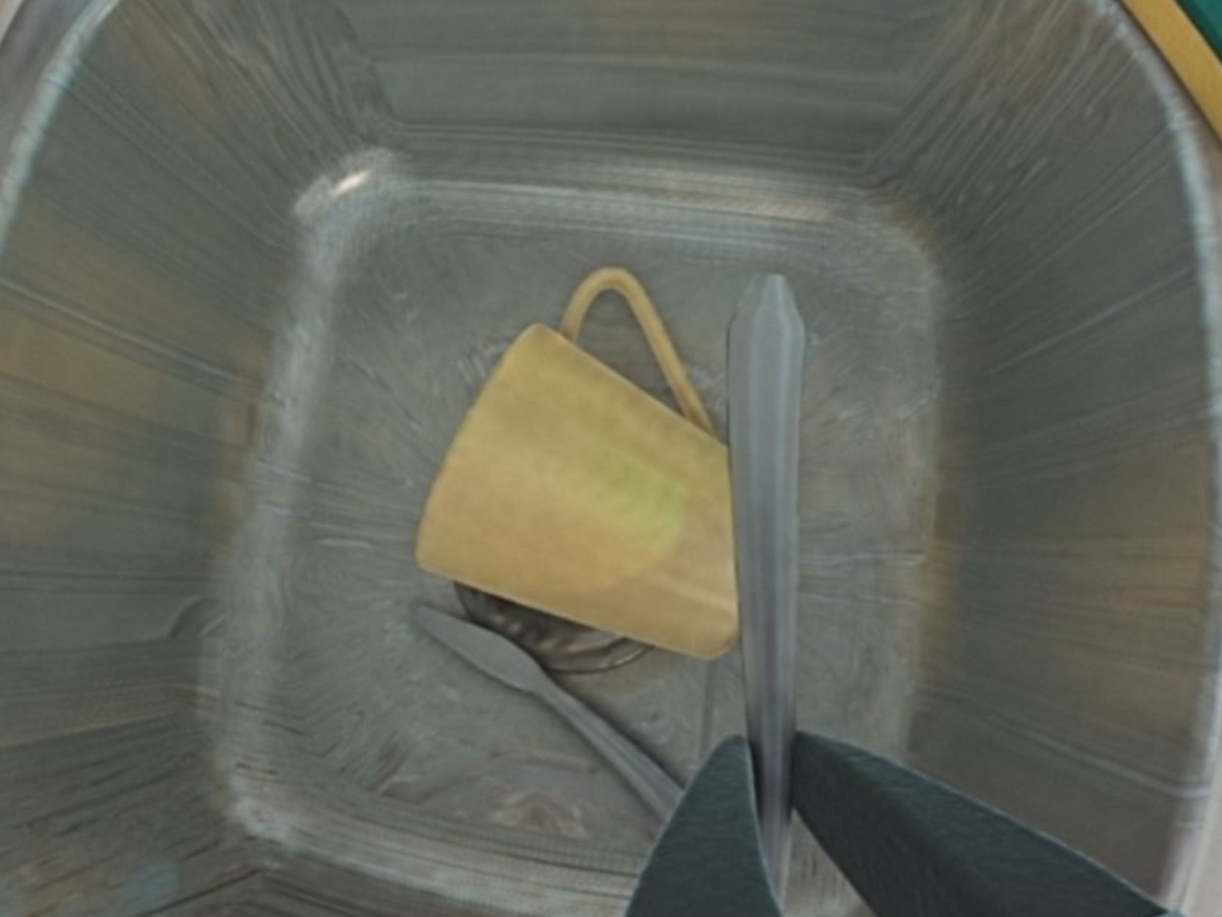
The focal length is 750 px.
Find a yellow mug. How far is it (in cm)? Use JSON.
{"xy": [655, 540], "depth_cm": 24.4}
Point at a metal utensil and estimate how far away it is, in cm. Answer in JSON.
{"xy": [613, 743], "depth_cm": 29.6}
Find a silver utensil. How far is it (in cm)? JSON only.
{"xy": [756, 369], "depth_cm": 14.2}
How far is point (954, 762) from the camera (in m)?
0.25
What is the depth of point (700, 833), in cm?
8.4
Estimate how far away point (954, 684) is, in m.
0.27
